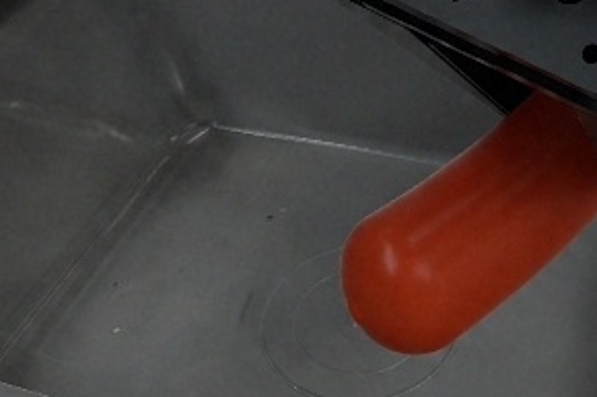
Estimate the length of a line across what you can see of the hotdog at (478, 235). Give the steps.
Physical size ≈ 2.6 cm
Endpoints: (432, 173), (518, 289)
Size in pixels = sqrt((518 - 432)^2 + (289 - 173)^2) = 144 px
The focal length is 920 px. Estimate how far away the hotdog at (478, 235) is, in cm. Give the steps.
Depth = focal length * physical size / size in pixels = 920 * 2.6 / 144 = 16.6 cm
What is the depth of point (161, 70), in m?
0.325
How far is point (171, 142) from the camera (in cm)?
33.1
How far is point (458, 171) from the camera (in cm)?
16.5
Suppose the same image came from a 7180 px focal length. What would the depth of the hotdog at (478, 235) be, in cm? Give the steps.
Depth = focal length * physical size / size in pixels = 7180 * 2.6 / 144 = 129.6 cm
